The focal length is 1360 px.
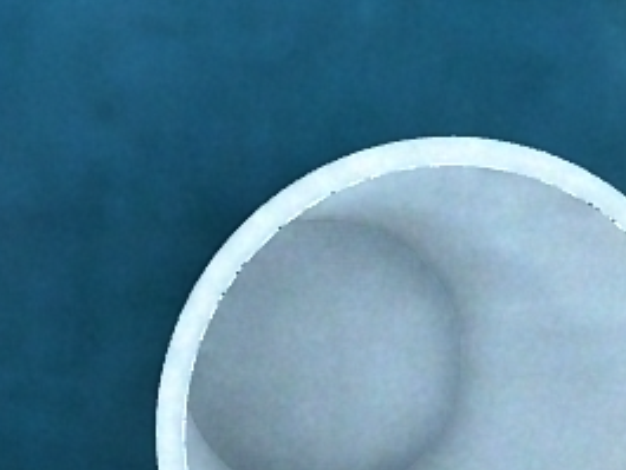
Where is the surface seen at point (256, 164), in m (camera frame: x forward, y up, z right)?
(0.257, 0.013, -0.011)

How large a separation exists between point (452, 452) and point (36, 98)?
99mm

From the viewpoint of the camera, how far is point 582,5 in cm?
26.8

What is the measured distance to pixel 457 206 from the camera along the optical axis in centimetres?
21.0

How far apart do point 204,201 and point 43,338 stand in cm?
3.9

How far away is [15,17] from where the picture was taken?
0.813 ft

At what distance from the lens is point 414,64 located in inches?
10.32

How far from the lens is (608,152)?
0.884 ft

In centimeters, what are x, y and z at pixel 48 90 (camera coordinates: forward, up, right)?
(24.9, 2.7, -4.9)

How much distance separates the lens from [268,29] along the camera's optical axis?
25.7cm

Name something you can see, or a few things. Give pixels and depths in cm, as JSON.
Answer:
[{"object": "white paper cup", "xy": [504, 409], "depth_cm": 23.9}]

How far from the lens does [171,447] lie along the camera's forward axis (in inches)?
6.62

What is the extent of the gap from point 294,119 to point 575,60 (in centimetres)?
5.4

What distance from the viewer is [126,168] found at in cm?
25.2

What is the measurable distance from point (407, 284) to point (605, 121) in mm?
49
